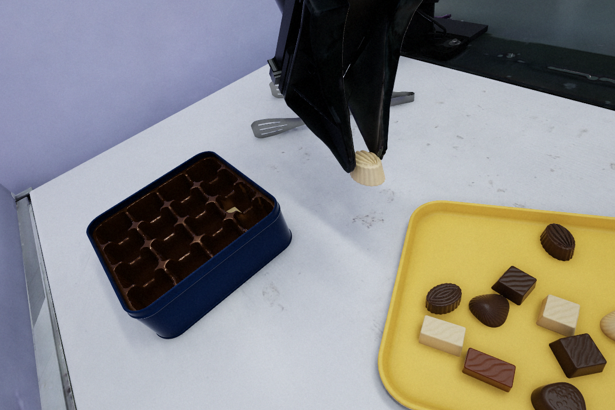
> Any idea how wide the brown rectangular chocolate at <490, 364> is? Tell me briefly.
Probably around 22 mm.
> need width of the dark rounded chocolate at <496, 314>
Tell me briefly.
Maybe 33 mm.
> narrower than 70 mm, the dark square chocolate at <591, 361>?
Yes
